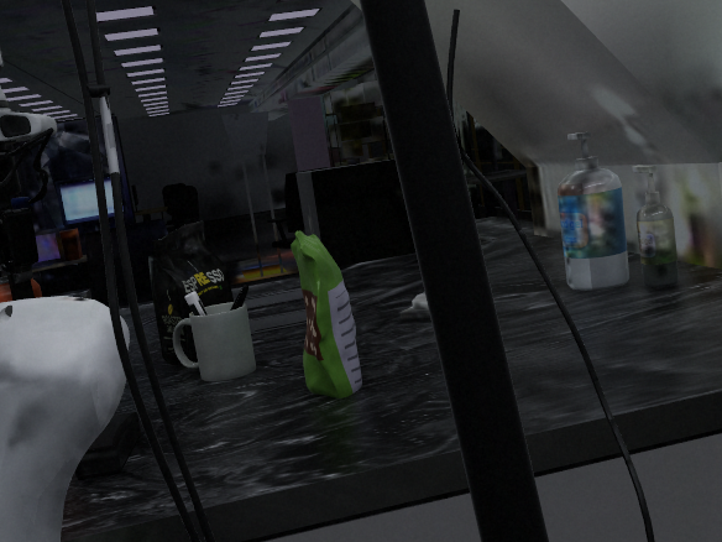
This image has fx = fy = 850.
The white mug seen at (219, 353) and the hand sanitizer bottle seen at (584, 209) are 62.3 cm apart.
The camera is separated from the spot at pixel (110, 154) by 45.8 cm.
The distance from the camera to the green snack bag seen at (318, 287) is 99.6 cm.
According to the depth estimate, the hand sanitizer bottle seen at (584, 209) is 137.0 cm from the camera.
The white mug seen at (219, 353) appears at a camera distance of 118.6 cm.
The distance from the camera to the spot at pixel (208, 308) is 125.0 cm.
